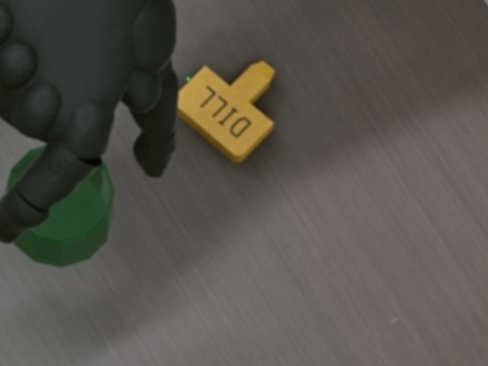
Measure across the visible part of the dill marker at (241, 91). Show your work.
Real size: about 5.7 cm
Endpoints: (203, 136), (266, 63)
Apparent size = sqrt((266 - 203)^2 + (136 - 63)^2) = 96 px
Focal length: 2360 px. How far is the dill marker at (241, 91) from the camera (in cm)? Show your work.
Depth = focal length * real size / apparent size = 2360 * 5.7 / 96 = 140.1 cm
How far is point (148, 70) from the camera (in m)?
1.16
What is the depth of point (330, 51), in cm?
136.5
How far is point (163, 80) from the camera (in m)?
1.18
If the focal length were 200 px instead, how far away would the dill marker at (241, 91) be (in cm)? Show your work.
Depth = focal length * real size / apparent size = 200 * 5.7 / 96 = 11.9 cm
